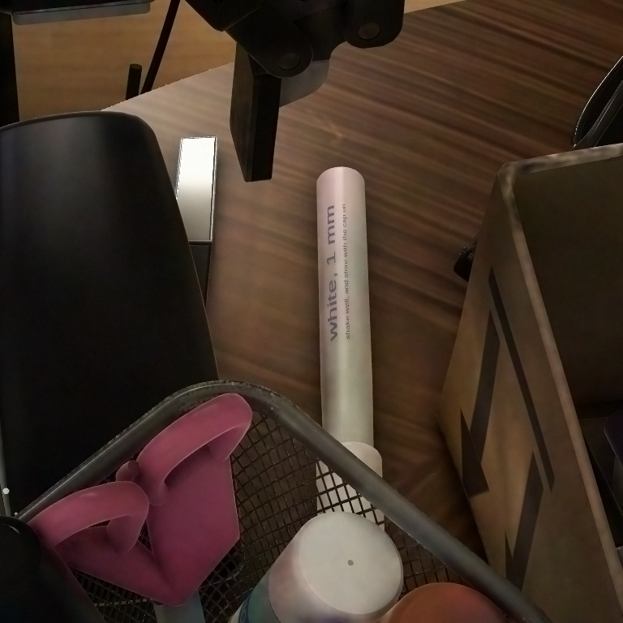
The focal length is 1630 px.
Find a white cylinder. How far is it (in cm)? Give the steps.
Location: (348, 416)
Endpoints: (318, 308), (369, 307)
Apparent size = √((369 - 318)² + (308 - 307)²) = 51 px
Physical size ≈ 1.4 cm
Depth = focal length × physical size / apparent size = 1630 × 1.4 / 51 = 44.7 cm
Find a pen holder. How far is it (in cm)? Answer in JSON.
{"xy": [140, 438], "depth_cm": 32.1}
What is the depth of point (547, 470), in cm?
35.1
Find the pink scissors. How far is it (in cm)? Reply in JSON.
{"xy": [176, 474], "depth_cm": 30.5}
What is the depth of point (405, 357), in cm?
47.2
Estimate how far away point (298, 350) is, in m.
0.472
